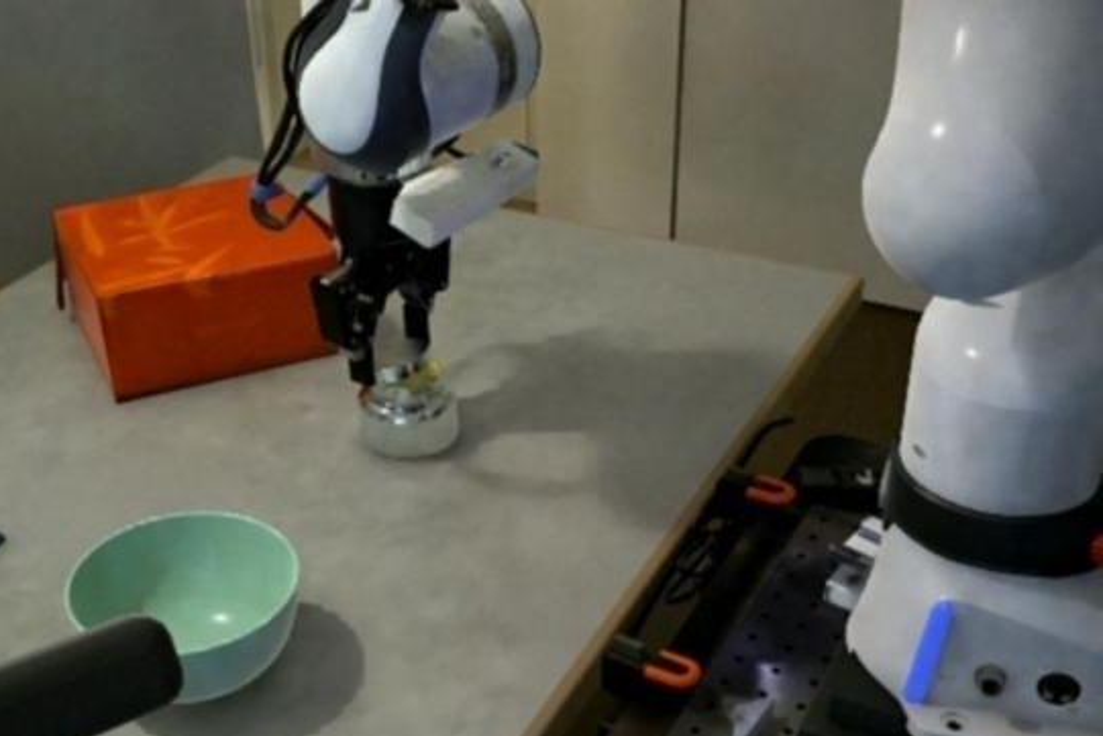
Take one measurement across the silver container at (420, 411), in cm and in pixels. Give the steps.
Actual size ≈ 8.6 cm
Edge pixels: (358, 436), (456, 398)
Size in the image = √((456 - 358)² + (436 - 398)²) = 105 px
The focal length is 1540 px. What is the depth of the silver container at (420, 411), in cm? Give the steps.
Depth = focal length × actual size / size in the image = 1540 × 8.6 / 105 = 126.1 cm
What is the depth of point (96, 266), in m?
1.33
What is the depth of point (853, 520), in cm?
112.5
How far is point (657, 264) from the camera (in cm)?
153.2
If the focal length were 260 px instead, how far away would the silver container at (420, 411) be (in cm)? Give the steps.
Depth = focal length × actual size / size in the image = 260 × 8.6 / 105 = 21.3 cm
